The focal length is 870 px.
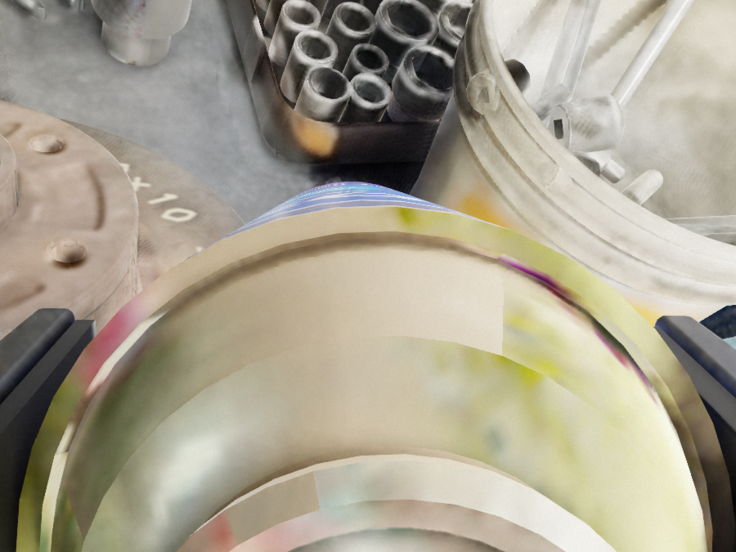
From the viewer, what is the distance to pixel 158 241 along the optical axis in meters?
0.362

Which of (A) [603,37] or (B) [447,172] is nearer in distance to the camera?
(B) [447,172]

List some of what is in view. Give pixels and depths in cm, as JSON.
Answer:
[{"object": "large grey socket", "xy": [141, 31], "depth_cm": 46.3}]

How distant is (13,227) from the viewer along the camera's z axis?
0.954ft

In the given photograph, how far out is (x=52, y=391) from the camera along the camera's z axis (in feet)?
0.252

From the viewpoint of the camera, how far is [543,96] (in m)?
0.348

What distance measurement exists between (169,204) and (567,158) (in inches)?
6.90

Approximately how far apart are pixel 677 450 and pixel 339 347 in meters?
0.026

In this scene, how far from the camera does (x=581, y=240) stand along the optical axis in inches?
13.07

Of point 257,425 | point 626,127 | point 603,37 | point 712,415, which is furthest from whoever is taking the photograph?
point 626,127

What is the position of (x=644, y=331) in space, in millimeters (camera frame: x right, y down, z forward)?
(21, 4, 65)

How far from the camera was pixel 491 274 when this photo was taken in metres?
0.062

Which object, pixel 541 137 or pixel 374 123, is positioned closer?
pixel 541 137

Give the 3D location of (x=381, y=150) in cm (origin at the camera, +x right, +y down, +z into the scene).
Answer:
(0.8, -7.3, 50.5)

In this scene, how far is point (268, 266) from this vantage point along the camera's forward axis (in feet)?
0.207

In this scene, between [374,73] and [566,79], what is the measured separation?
0.128 m

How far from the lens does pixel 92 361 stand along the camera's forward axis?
64 mm

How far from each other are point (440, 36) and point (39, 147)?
281 mm
